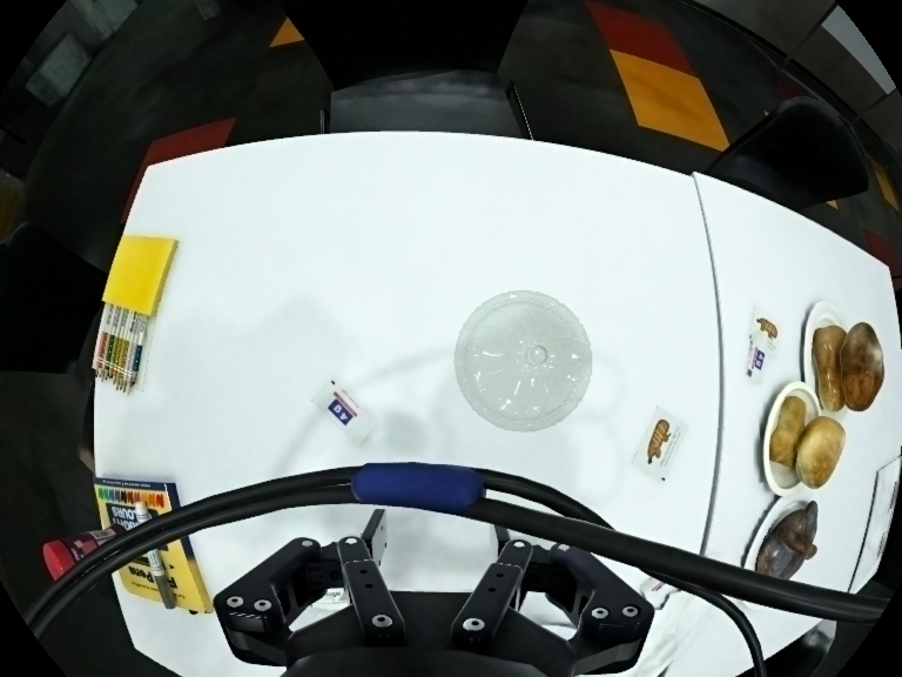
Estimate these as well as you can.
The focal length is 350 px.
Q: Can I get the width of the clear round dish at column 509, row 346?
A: approximately 12 centimetres
